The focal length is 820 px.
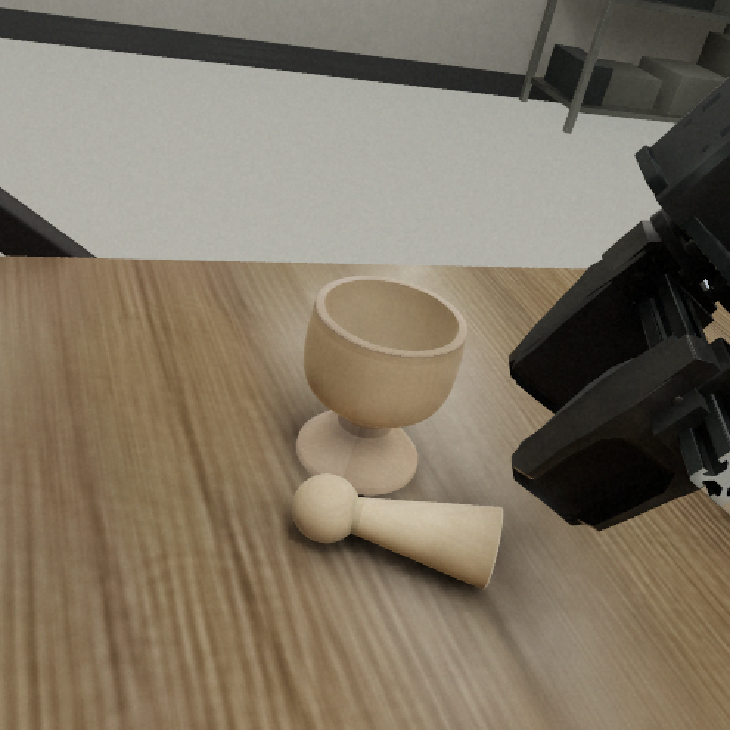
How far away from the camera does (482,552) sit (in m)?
0.225

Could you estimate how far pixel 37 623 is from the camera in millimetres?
200

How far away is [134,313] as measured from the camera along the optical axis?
0.330 metres

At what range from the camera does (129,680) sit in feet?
0.628

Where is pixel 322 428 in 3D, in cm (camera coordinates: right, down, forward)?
(-1.4, 2.1, 27.2)

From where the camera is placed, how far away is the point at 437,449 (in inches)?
11.53

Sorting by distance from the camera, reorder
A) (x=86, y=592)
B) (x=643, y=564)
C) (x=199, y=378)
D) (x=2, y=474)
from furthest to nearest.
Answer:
(x=199, y=378), (x=643, y=564), (x=2, y=474), (x=86, y=592)

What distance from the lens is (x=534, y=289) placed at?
1.387ft

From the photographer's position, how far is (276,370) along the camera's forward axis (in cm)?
31.5

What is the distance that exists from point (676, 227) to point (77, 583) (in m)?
0.175

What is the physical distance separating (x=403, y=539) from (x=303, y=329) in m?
0.136

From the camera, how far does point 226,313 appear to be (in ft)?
1.127

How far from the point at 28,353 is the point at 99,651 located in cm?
13.4

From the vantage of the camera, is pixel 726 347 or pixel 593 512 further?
pixel 593 512

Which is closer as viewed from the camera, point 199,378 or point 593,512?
point 593,512

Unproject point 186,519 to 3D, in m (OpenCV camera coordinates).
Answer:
(-0.053, 0.046, 0.240)

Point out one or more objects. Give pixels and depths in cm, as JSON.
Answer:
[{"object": "wooden cup", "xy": [357, 354], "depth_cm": 23.3}]

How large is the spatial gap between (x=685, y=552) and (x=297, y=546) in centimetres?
13.2
